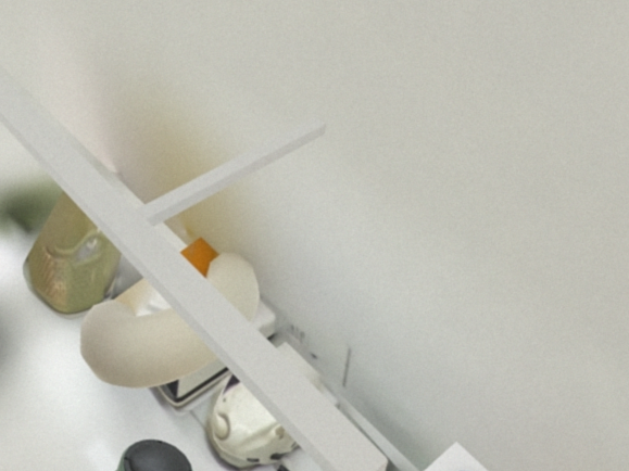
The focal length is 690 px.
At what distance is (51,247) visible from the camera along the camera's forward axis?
120.9 cm

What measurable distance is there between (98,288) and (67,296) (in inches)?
2.02

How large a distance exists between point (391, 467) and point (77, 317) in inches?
22.04

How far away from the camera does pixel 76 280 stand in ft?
3.82

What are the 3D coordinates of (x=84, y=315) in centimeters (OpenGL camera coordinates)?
(-39.1, -13.7, -115.7)

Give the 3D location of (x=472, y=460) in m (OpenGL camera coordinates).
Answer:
(0.182, -0.264, -0.862)

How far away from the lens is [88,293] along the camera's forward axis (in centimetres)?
114.6

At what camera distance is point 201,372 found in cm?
104.7

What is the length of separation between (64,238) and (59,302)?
0.15 m

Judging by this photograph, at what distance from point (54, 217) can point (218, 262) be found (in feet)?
1.24

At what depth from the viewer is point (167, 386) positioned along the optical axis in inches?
40.40

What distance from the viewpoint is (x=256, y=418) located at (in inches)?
38.75

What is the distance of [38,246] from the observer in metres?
1.21

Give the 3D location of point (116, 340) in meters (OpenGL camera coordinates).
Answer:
(-0.226, -0.121, -0.785)

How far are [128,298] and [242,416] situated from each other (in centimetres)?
28.6

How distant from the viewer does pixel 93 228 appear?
124.9 cm

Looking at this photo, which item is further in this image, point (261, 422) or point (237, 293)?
point (261, 422)

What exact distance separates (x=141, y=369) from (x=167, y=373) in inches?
1.25

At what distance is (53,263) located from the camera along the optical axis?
1.19 meters
